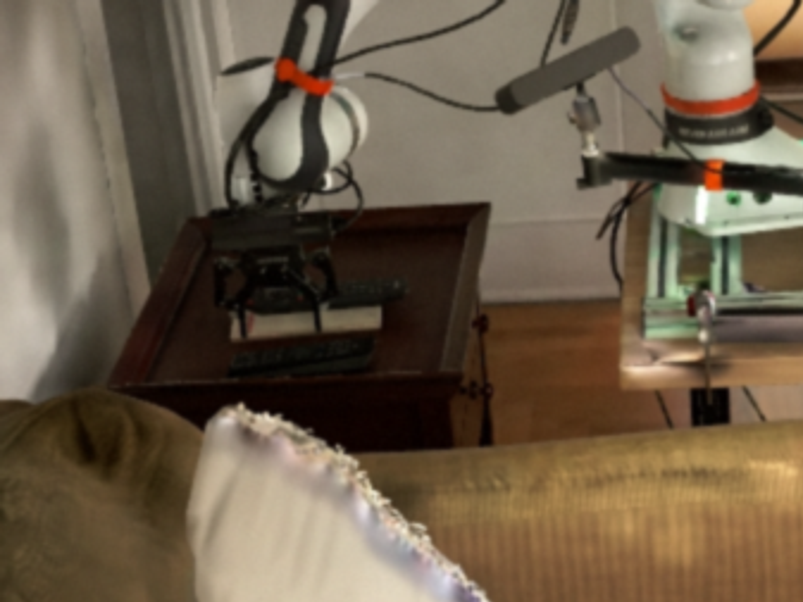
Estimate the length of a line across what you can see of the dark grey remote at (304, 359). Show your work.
Physical span ≈ 17.7 cm
Edge pixels: (229, 369), (374, 350)
Span in the image = √((374 - 229)² + (369 - 350)²) = 146 px
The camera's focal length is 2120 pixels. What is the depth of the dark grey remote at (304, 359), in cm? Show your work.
Distance = focal length · physical span / span in the image = 2120 · 17.7 / 146 = 257.0 cm
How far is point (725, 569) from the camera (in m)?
2.17
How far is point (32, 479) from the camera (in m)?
1.99
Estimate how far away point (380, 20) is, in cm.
393.3
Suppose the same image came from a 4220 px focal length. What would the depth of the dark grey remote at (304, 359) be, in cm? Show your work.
Distance = focal length · physical span / span in the image = 4220 · 17.7 / 146 = 511.6 cm
